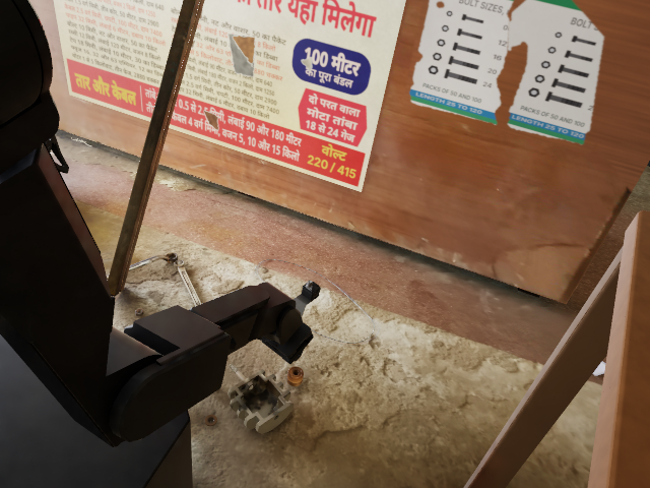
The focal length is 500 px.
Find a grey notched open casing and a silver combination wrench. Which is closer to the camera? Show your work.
Grey notched open casing: pixel (274, 403), depth ≈ 97.3 cm
Silver combination wrench: pixel (183, 272), depth ≈ 122.8 cm
Compare the depths: 97.3 < 122.8
Closer to the camera: grey notched open casing
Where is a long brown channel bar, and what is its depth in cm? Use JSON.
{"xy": [145, 174], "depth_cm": 105.9}
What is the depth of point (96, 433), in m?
0.516
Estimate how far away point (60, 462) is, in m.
0.601
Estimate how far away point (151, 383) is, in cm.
50.4
